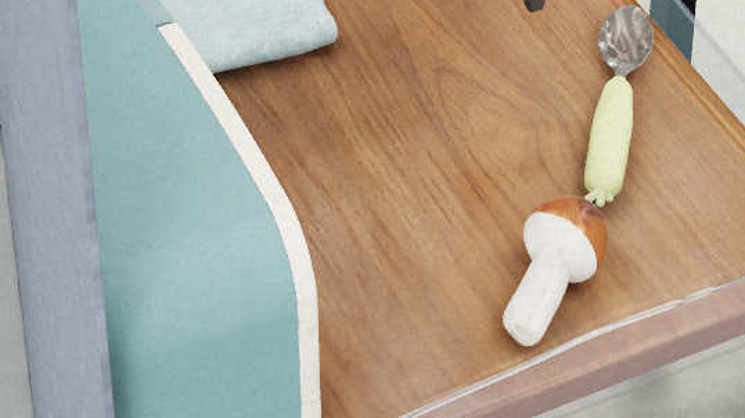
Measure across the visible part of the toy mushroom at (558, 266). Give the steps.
True size ≈ 7.4 cm
Edges: (542, 336), (576, 196)
Size in the image = √((576 - 542)² + (336 - 196)²) = 144 px
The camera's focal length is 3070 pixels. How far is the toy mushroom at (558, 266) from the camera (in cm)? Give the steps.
Distance = focal length · true size / size in the image = 3070 · 7.4 / 144 = 157.8 cm
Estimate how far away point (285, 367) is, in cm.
139.6
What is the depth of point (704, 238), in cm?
158.5
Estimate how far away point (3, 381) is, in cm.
144.6
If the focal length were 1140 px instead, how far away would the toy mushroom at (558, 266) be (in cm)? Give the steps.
Distance = focal length · true size / size in the image = 1140 · 7.4 / 144 = 58.6 cm
